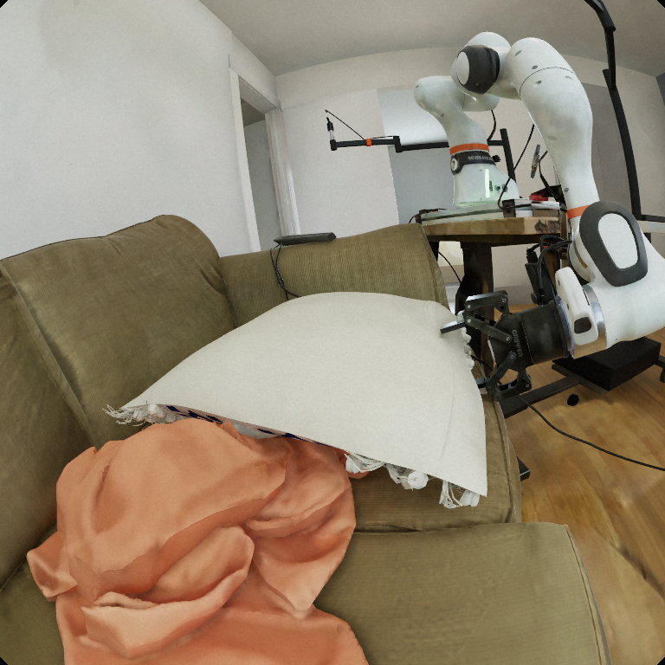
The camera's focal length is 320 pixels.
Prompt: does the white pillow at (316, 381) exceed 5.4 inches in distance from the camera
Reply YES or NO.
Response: YES

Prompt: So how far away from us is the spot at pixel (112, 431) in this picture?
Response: It's about 17.6 inches away.

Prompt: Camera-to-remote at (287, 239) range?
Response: 34.3 inches.

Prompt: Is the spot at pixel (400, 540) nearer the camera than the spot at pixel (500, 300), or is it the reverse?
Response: The spot at pixel (400, 540) is closer to the camera.

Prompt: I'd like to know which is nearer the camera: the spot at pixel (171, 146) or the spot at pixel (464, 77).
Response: That's the spot at pixel (464, 77).

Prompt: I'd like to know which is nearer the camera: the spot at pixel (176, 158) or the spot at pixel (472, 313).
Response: Looks like the spot at pixel (472, 313).

